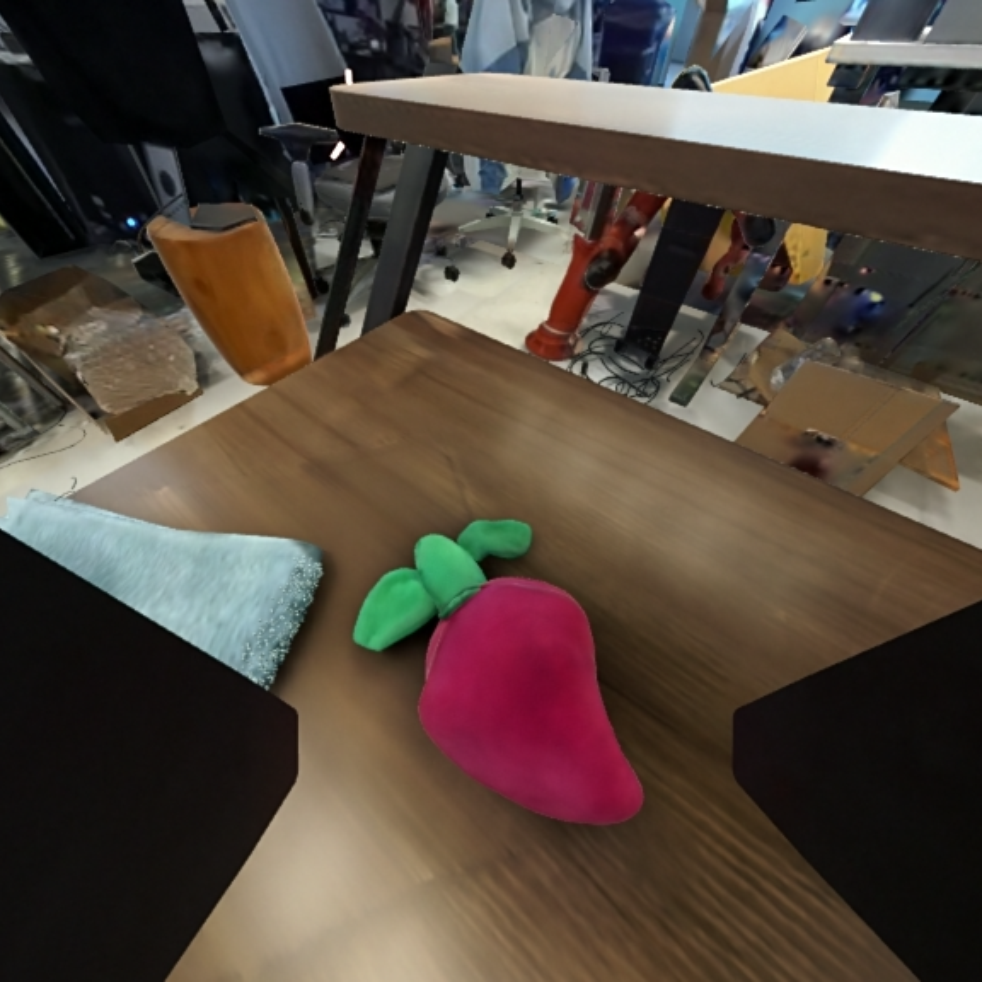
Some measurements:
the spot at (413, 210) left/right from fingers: 5.4 cm to the left
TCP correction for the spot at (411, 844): 2.7 cm to the left, then 6.7 cm down
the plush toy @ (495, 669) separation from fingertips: 4.6 cm
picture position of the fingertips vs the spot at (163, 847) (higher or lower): higher
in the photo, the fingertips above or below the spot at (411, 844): above
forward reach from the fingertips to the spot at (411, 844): 5.2 cm
